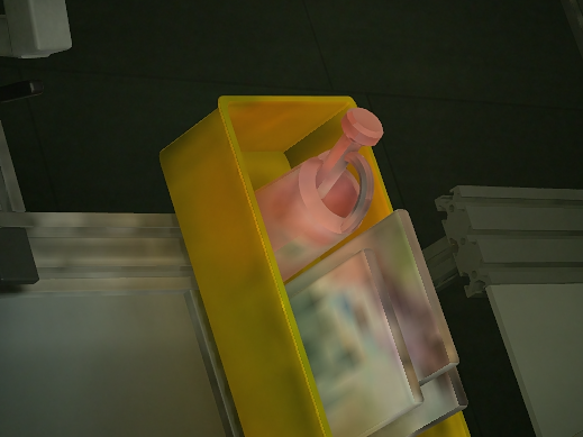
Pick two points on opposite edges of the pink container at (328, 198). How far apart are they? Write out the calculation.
Actual size ≈ 6.1 cm
Edges: (299, 164), (355, 229)
Size in pixels = √((355 − 299)² + (229 − 164)²) = 86 px
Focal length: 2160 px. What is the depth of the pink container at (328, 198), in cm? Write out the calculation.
Depth = focal length × actual size ÷ size in pixels = 2160 × 6.1 ÷ 86 = 153.2 cm
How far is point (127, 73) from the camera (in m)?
2.72
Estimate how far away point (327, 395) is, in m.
1.49
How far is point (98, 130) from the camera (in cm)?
264.2
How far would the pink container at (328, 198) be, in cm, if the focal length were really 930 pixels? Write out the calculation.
Depth = focal length × actual size ÷ size in pixels = 930 × 6.1 ÷ 86 = 66.0 cm
